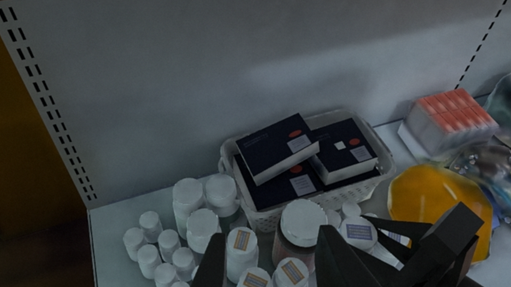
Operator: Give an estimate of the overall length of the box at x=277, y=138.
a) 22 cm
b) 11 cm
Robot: b)
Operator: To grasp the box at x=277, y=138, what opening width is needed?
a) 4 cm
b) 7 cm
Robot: b)
